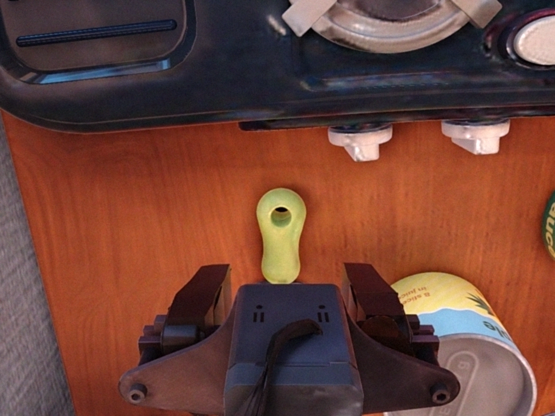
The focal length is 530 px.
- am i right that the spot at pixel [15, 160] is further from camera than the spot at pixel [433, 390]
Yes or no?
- yes
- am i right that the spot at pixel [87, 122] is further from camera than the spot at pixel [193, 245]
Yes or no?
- no
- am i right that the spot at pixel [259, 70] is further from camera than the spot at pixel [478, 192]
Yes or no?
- no
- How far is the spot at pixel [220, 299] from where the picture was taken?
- It's roughly 19.0 centimetres from the lens.
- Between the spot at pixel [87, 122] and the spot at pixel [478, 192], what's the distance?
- That's roughly 17.7 centimetres.
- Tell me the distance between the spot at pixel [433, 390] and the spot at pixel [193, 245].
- ~14.5 centimetres
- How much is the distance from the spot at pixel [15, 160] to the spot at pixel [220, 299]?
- My estimate is 13.4 centimetres.
